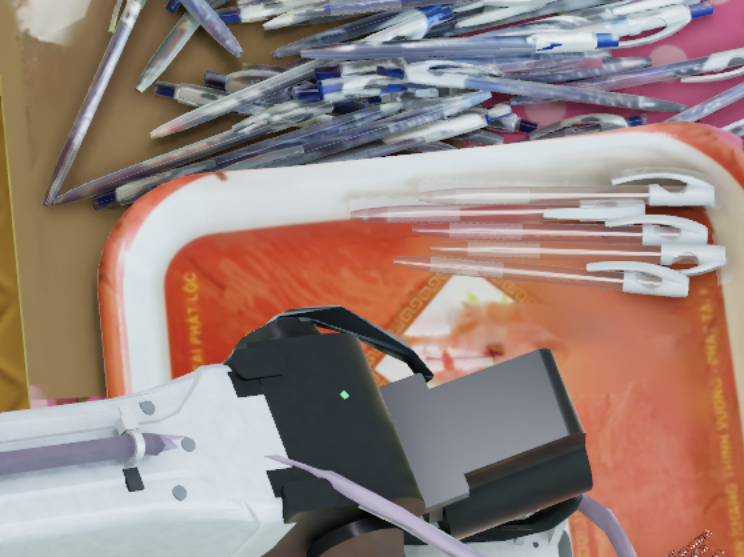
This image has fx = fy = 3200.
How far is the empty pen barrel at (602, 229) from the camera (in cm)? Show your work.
Physical span ~ 13.7 cm
Edge pixels: (412, 229), (708, 229)
Apparent span = 708 - 412 = 296 px
Distance = focal length * physical span / apparent span = 3200 * 13.7 / 296 = 148.1 cm
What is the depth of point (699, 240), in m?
1.486
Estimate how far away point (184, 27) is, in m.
1.527
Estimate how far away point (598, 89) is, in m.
1.516
